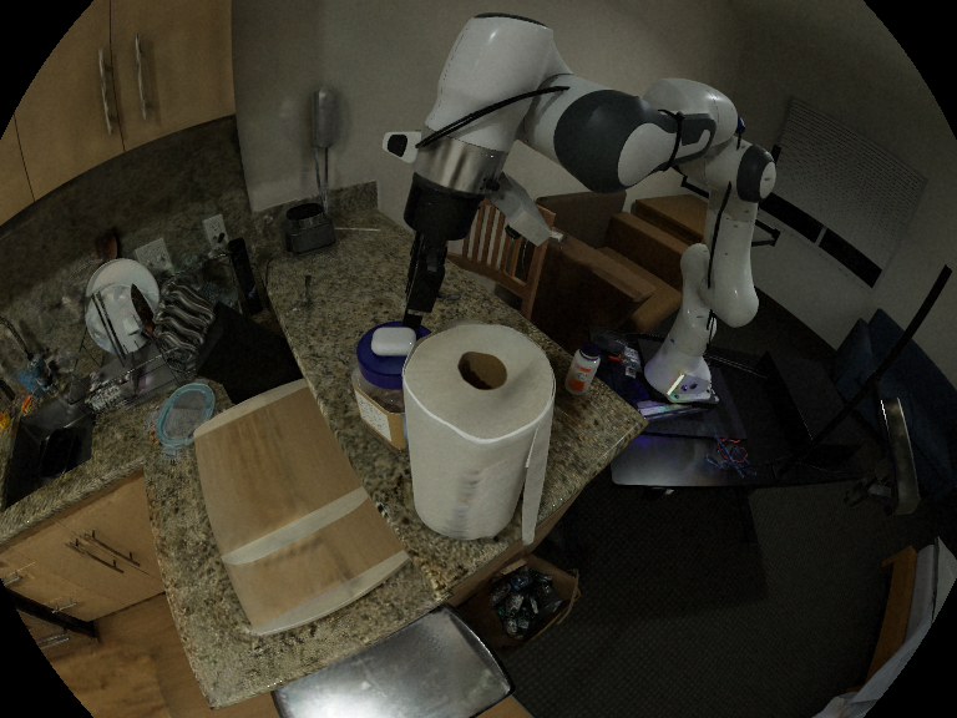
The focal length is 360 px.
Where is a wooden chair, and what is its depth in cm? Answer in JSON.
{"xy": [526, 296], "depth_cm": 135.4}
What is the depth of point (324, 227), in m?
0.96
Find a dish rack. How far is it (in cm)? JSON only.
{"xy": [161, 373], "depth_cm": 73.7}
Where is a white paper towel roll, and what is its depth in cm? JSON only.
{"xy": [465, 370], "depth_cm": 34.9}
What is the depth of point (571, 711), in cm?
83.9
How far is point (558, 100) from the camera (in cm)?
25.8
